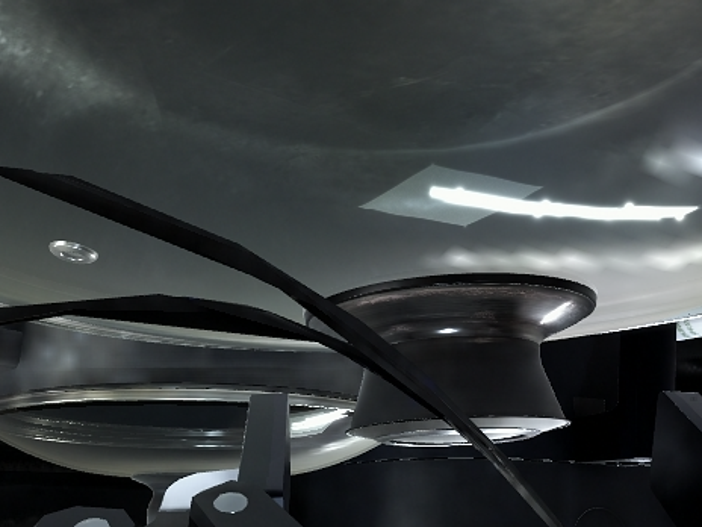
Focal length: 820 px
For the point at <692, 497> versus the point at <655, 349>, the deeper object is the point at <655, 349>.
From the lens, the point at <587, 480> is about 51.4 cm away.
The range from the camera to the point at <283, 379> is 30.8 cm.
